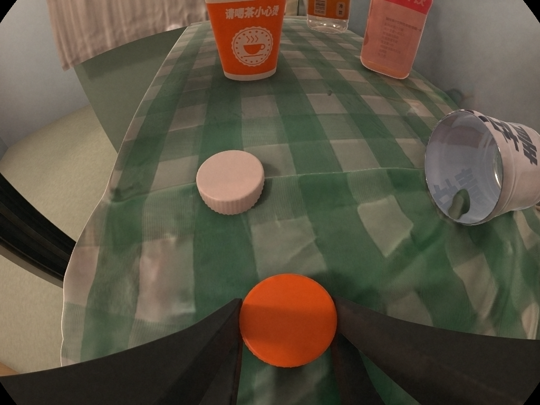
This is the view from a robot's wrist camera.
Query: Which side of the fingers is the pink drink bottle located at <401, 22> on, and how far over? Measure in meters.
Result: 0.151 meters to the right.
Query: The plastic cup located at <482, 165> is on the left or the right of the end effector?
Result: Right for the plastic cup located at <482, 165>.
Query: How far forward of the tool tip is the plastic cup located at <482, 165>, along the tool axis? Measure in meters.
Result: Something like 0.072 meters.
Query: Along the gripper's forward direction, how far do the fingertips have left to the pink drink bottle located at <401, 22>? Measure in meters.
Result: Roughly 0.140 meters ahead of the tips.
